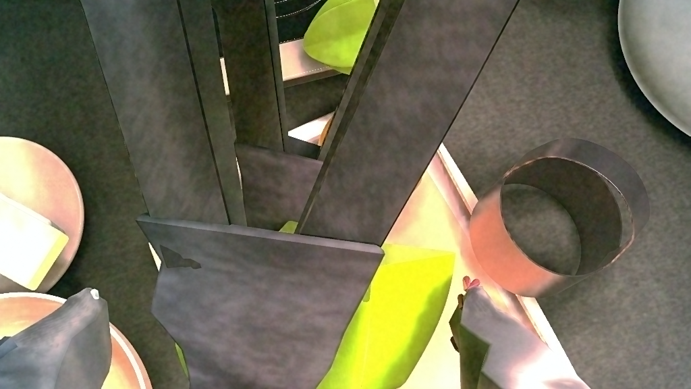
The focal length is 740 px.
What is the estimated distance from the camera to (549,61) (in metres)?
0.384

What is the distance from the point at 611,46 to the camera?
387 mm

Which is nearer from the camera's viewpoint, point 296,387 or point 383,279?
point 296,387

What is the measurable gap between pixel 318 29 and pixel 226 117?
0.246m

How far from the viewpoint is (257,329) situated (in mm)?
89

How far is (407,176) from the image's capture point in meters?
0.078

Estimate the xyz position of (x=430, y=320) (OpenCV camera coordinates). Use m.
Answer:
(0.014, 0.021, 0.124)

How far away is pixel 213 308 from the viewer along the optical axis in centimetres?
8.8

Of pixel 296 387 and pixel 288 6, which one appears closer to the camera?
pixel 296 387

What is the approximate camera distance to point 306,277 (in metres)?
0.086

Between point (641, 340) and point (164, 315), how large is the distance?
1.005ft

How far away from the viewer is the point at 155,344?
0.343 metres

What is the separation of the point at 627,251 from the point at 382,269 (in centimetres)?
27.3

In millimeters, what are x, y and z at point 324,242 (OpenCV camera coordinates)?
(-2, 5, 82)

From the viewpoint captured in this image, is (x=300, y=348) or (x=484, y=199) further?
(x=484, y=199)

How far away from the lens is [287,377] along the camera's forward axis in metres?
0.094

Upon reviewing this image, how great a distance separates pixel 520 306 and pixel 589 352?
0.038 m
